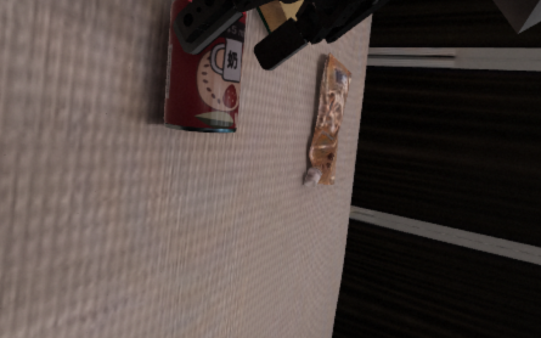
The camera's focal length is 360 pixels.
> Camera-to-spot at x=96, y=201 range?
215 millimeters
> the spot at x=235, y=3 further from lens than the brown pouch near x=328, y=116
No
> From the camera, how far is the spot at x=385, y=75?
1055 millimeters
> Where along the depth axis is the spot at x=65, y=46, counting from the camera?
178 millimeters
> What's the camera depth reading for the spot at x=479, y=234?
1230 millimeters
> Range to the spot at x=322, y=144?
508 millimeters
